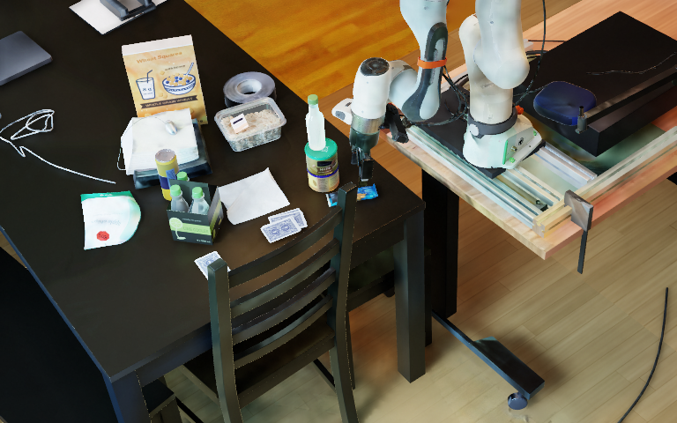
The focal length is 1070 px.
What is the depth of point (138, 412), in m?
2.641
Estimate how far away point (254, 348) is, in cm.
272.2
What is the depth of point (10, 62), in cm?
342.8
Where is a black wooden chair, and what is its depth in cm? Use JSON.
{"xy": [221, 375], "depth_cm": 268.8}
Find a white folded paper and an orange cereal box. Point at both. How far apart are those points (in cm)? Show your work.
White folded paper: at (267, 195), depth ≈ 291.3 cm
Orange cereal box: at (149, 63), depth ≈ 298.2 cm
Gap across the image ≈ 49.7 cm
Depth gap = 298.2 - 291.3 = 6.9 cm
Total distance = √(gap across the image² + depth gap²) = √(49.7² + 6.9²) = 50.2 cm
